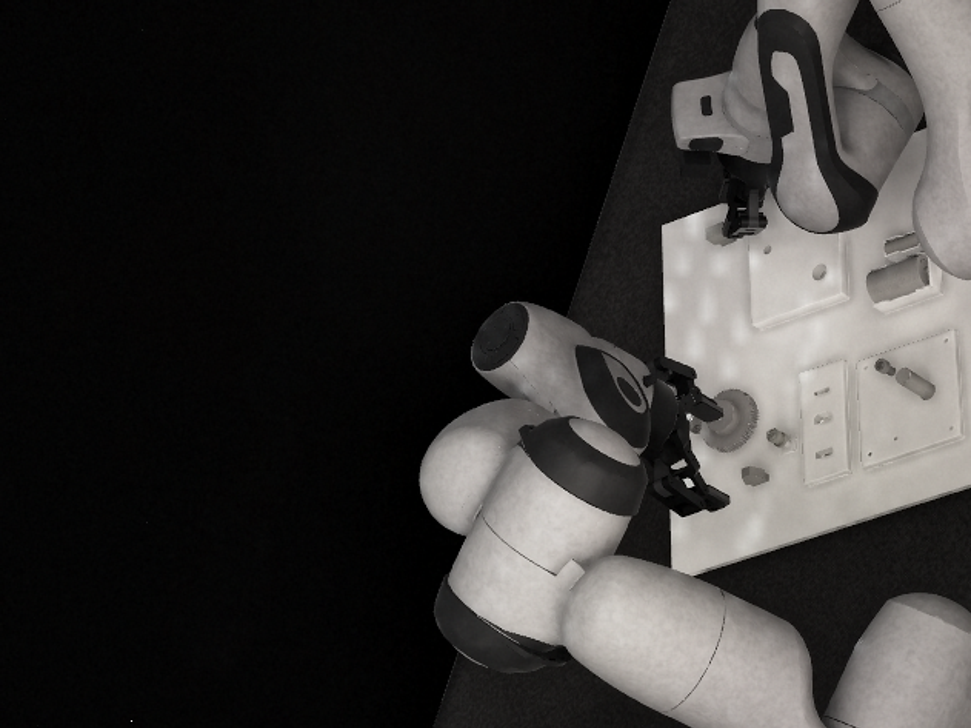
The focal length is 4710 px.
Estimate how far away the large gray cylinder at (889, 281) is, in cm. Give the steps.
Actual size ≈ 6.1 cm
Endpoints: (867, 289), (927, 269)
Size in pixels = sqrt((927 - 867)^2 + (289 - 269)^2) = 63 px
Depth = focal length * actual size / size in pixels = 4710 * 6.1 / 63 = 456.0 cm
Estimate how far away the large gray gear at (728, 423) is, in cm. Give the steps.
Actual size ≈ 6.1 cm
Endpoints: (715, 449), (745, 392)
Size in pixels = sqrt((745 - 715)^2 + (449 - 392)^2) = 64 px
Depth = focal length * actual size / size in pixels = 4710 * 6.1 / 64 = 448.9 cm
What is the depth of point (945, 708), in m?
3.794
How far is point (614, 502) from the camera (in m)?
3.746
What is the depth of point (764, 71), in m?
4.177
